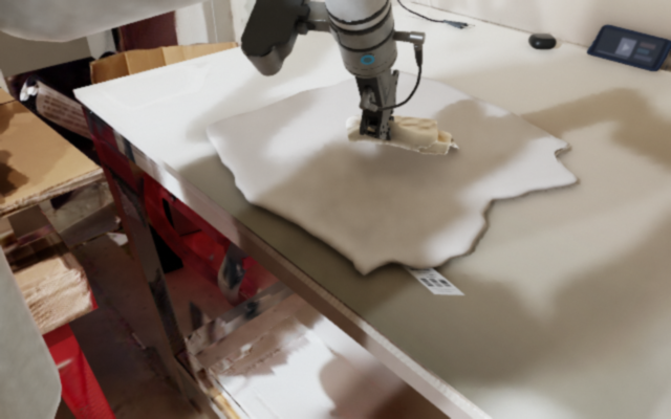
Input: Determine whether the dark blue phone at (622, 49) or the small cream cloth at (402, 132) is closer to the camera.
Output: the small cream cloth
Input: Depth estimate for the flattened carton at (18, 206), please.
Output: around 71.2 centimeters
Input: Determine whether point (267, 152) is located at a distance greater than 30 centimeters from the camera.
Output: yes
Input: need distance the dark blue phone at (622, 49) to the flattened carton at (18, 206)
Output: around 112.2 centimeters
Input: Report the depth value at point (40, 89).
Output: around 152.7 centimeters
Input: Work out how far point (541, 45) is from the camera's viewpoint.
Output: around 115.8 centimeters
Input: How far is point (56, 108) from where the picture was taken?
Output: around 156.6 centimeters
